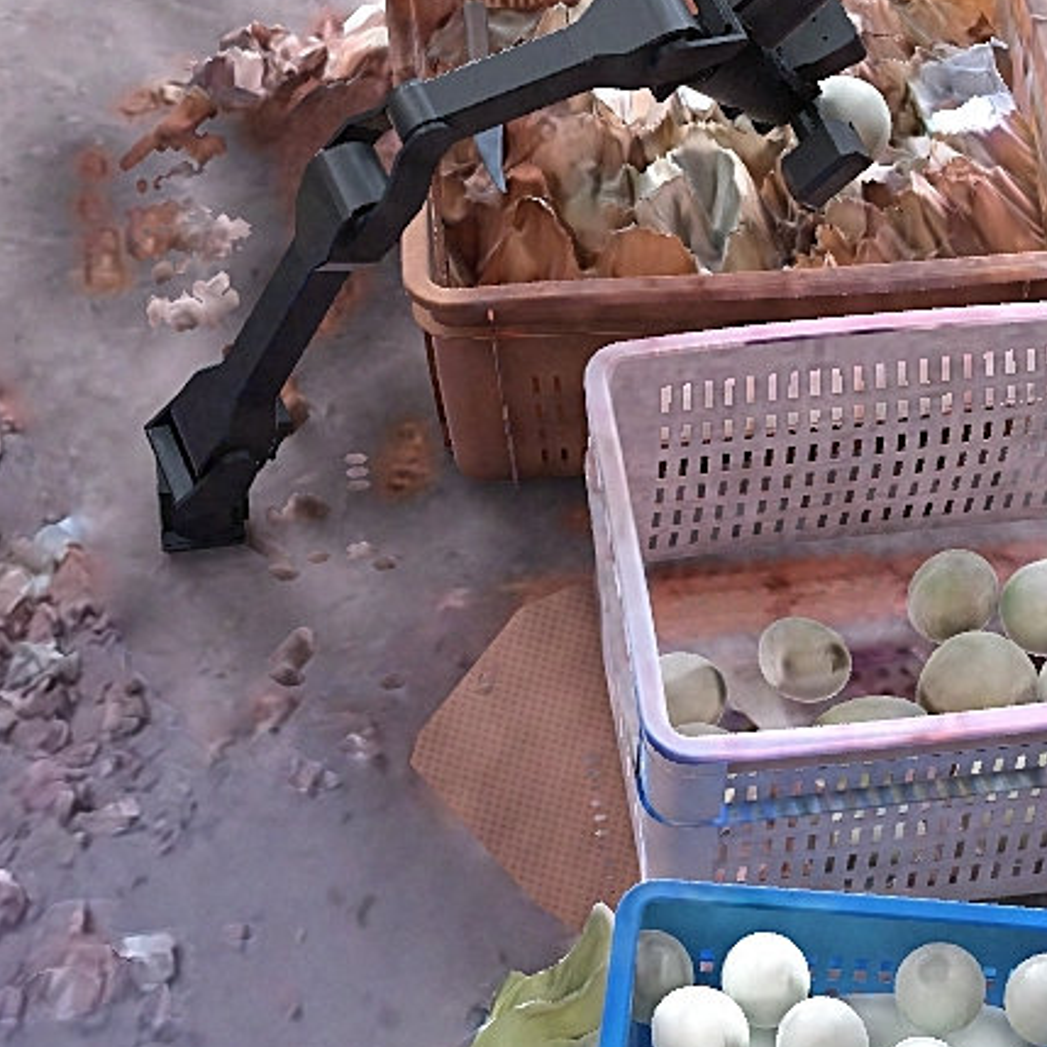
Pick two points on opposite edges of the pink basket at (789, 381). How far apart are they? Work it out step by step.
Physical size ≈ 43.9 cm
Opposite edges: (955, 307), (1008, 895)
Apparent size = √((1008 − 955)² + (895 − 307)²) = 590 px
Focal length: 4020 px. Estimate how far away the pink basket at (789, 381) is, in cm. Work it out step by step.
Distance from the camera = focal length × physical size ÷ apparent size = 4020 × 43.9 ÷ 590 = 299.1 cm
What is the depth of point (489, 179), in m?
3.132
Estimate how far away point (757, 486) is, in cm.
311.4
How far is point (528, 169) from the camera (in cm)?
310.4
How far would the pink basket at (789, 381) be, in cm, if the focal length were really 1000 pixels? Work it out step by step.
Distance from the camera = focal length × physical size ÷ apparent size = 1000 × 43.9 ÷ 590 = 74.4 cm
